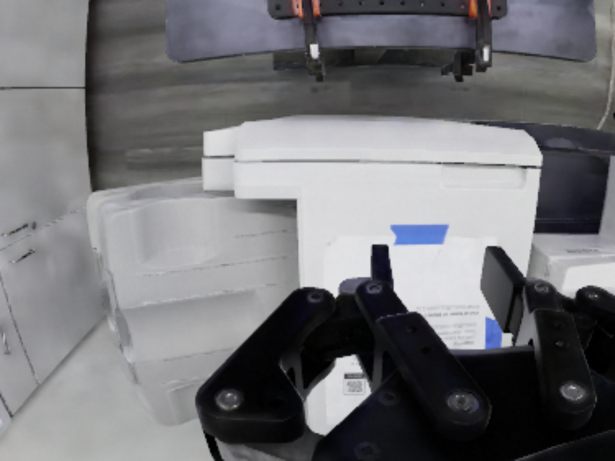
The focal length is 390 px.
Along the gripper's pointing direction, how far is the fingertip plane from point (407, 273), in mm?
Roughly 246 mm.
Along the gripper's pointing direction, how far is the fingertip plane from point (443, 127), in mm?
Roughly 304 mm.
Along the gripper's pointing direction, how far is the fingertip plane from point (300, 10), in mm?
Roughly 325 mm.
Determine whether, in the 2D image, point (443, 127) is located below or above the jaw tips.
Above.
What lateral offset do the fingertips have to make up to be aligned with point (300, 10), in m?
0.105 m left.
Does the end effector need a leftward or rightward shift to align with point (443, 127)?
Right.
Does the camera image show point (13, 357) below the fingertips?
Yes.
